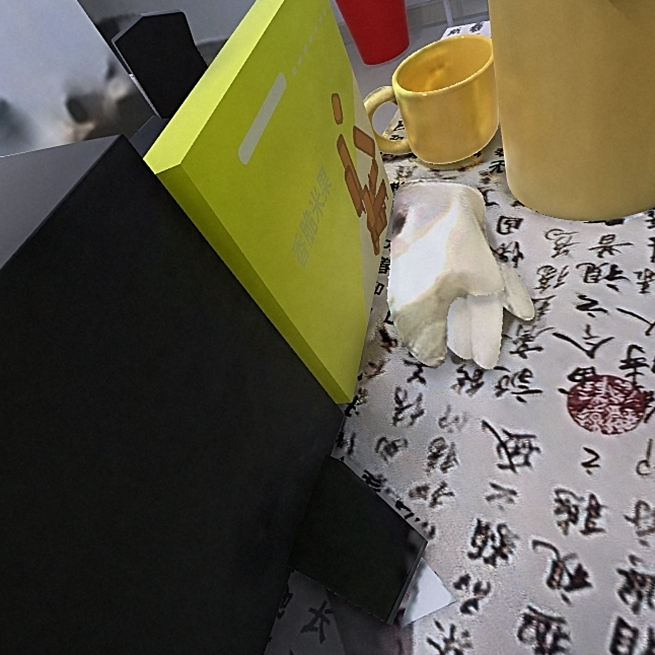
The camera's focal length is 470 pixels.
[INFO] Euclidean the white glove located at (x=435, y=247)–the white triangular sheet located at (x=426, y=583) (cm): 21.3
[INFO] measured distance the spot at (x=28, y=472) to the spot at (x=50, y=495) (cm): 1.1
[INFO] the white glove located at (x=435, y=247) observed depth (cm): 33.6
[INFO] sensor-to-white triangular sheet located at (x=426, y=583) distance (cm): 24.2
[INFO] lens-to-spot at (x=47, y=189) distance (cm): 15.5
[INFO] real distance the spot at (x=238, y=390) to the spot at (x=243, y=228) (cm): 7.5
[INFO] sensor-to-spot at (x=238, y=390) distance (cm): 22.2
[INFO] the spot at (x=486, y=105) camera distance (cm): 40.1
